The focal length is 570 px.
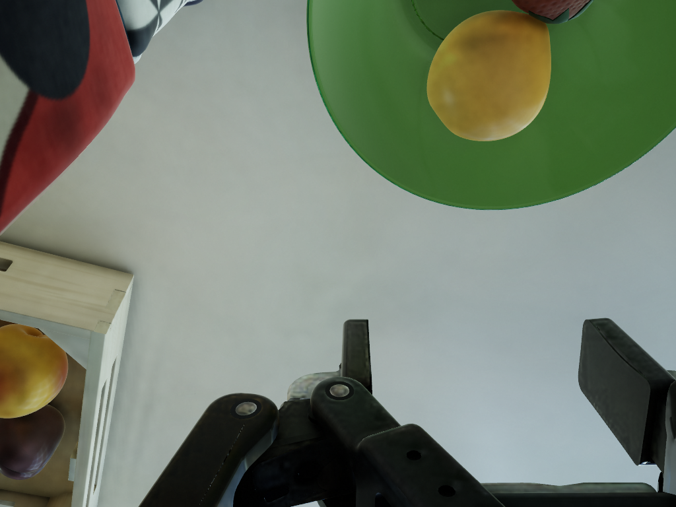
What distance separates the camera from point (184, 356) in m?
0.425

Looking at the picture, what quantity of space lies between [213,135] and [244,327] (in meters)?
0.148

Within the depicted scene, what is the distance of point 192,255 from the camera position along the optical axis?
36.9 cm

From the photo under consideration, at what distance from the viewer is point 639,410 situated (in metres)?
0.129

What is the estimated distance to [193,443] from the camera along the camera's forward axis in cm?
10.2

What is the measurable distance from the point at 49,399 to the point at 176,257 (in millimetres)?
127

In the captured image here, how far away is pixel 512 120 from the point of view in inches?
9.74

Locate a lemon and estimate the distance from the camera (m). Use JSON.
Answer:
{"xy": [482, 63], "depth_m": 0.241}

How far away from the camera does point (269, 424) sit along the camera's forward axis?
10.8 centimetres

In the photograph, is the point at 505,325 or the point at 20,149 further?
the point at 505,325

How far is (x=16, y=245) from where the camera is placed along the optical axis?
365 mm

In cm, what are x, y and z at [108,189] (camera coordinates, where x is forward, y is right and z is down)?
(34.0, -13.6, -3.8)

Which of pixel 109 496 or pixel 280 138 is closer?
pixel 280 138

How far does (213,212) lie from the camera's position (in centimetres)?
34.9

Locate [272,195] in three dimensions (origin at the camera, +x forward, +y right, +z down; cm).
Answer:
(34.2, -3.9, -3.5)

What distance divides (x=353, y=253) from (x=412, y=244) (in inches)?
1.49

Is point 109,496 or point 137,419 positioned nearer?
point 137,419

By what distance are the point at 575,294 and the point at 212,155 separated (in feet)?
0.829
